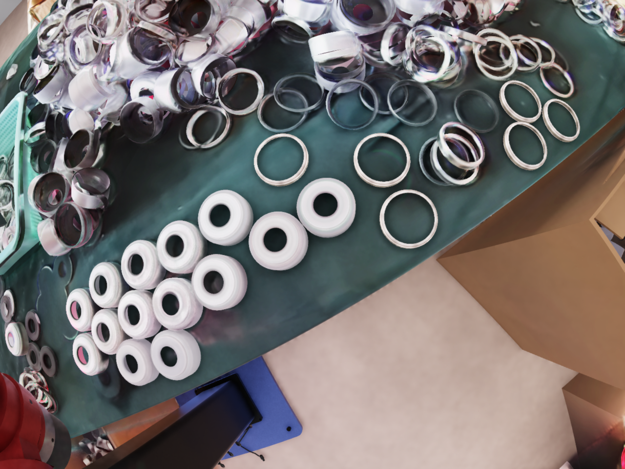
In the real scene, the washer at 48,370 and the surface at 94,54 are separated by 0.56 m, point to point.
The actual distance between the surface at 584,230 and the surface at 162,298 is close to 0.53 m.
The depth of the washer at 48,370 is 0.40 m.
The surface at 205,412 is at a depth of 0.75 m.
